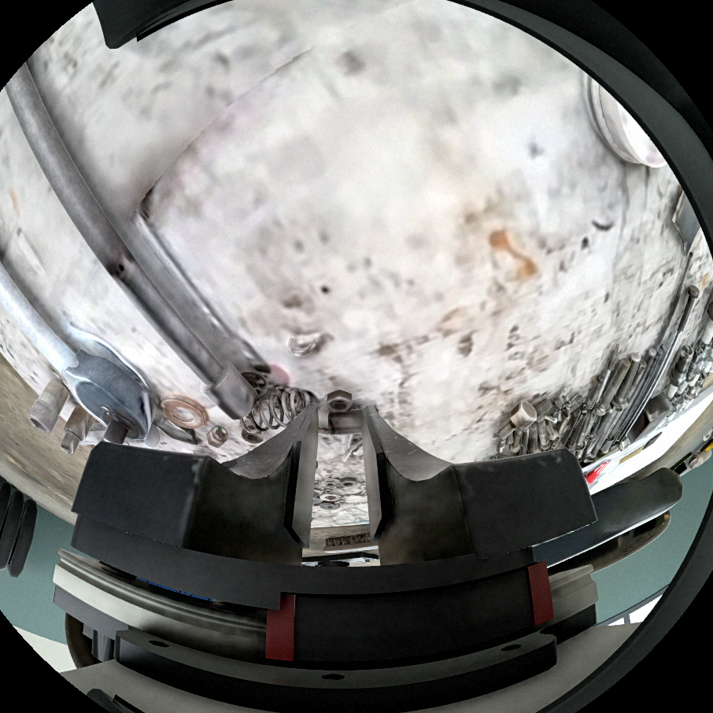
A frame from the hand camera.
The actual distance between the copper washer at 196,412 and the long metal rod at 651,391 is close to 36.8 cm.
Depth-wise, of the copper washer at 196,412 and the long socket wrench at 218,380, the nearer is the long socket wrench.
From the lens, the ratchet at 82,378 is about 11.3 cm away.
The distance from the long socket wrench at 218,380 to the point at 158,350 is 4.5 cm.
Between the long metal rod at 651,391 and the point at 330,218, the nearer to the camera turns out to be the point at 330,218.
